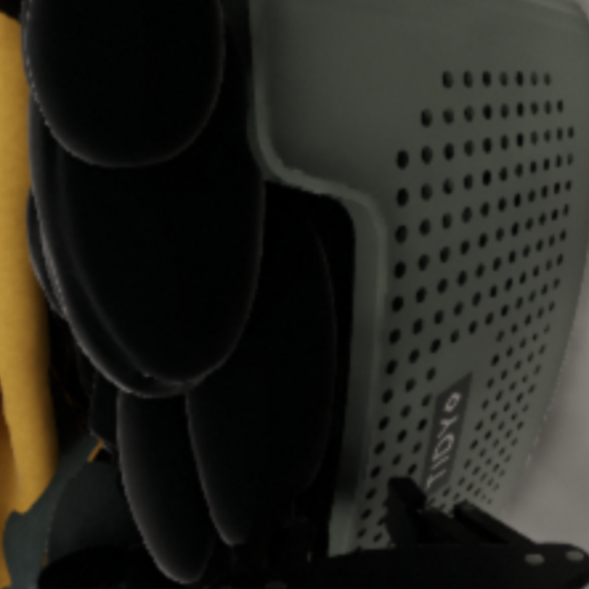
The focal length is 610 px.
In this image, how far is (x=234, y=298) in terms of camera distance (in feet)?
0.424

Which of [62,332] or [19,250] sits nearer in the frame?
[19,250]

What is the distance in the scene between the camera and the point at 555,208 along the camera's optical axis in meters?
0.226

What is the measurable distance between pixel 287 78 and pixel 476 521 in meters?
0.126

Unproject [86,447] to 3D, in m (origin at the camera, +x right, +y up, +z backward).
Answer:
(-0.086, -0.065, -0.241)

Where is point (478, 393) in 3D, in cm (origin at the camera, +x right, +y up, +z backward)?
(7.2, -3.9, -23.0)

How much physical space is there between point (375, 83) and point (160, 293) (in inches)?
3.01

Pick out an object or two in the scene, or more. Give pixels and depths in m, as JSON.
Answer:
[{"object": "grey-green storage box", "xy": [388, 49], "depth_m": 0.148}]

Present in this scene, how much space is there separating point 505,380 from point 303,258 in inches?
5.32

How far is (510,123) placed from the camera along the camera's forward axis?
0.191 metres

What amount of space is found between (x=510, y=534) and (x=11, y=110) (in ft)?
0.672

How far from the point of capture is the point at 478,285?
202mm

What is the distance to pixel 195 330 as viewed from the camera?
0.415ft

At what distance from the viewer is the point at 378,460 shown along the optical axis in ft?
0.651

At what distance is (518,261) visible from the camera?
0.216m

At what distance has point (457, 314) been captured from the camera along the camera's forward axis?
0.199m
